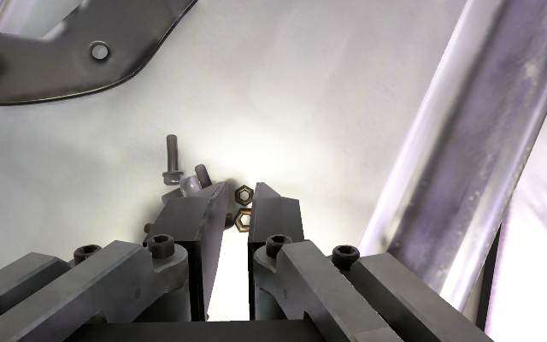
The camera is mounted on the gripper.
Q: Which object lies further away from the lens, the spot at pixel (136, 279) or the spot at pixel (470, 141)?
A: I think the spot at pixel (470, 141).
Q: Depth estimate for the tiny screw near (207, 179), please.
A: Roughly 16.5 centimetres.
Q: please estimate depth for the tiny nut near (237, 196)
A: 16.6 centimetres, roughly.
Q: Guess how far the spot at pixel (449, 207) is from the lens.
A: Roughly 15.7 centimetres from the viewpoint.
Q: does the spot at pixel (539, 194) exceed 10 centimetres in distance from the camera
A: yep
Q: Estimate the camera's range to the spot at pixel (75, 217).
A: Depth: 16.9 centimetres.
